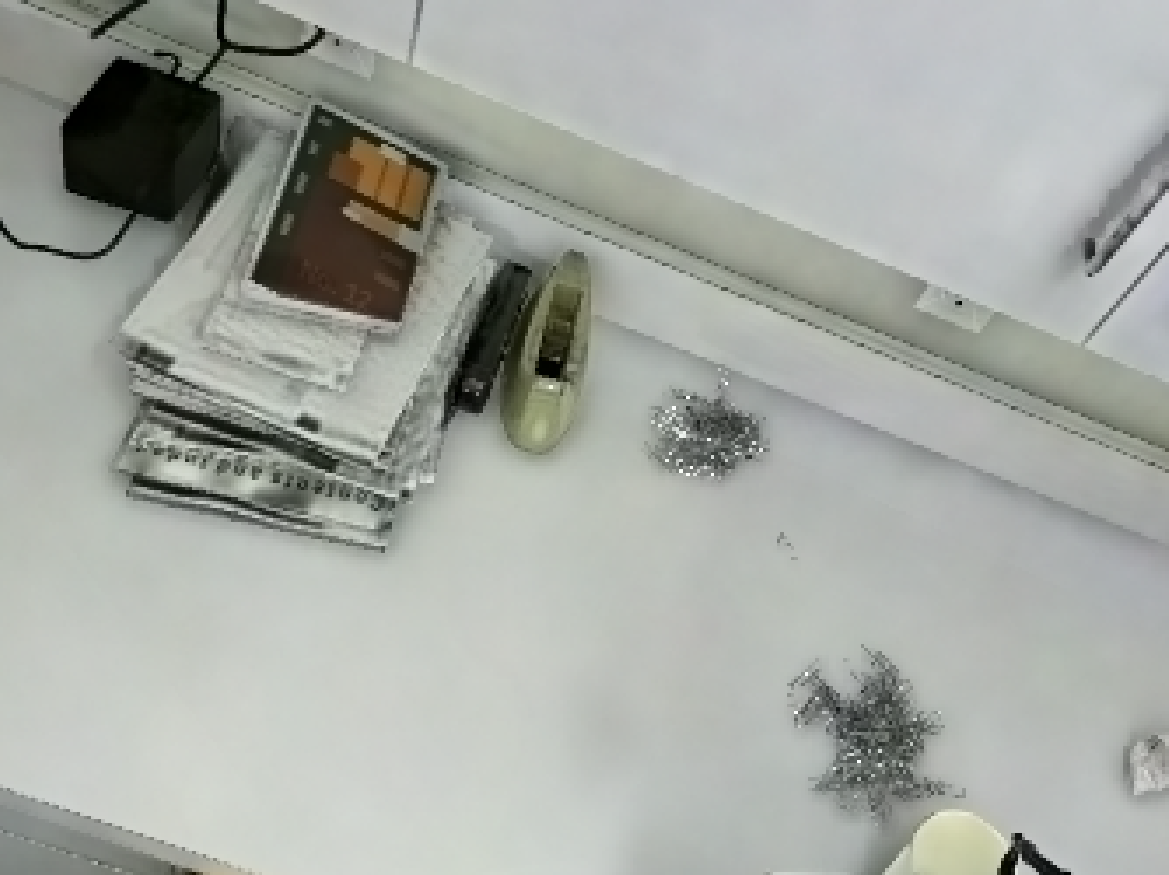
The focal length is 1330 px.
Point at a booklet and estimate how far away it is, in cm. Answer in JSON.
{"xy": [327, 246], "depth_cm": 109.4}
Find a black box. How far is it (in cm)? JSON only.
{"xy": [106, 141], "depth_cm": 113.1}
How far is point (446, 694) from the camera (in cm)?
102.8
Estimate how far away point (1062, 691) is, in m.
1.224
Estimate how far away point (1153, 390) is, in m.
1.255
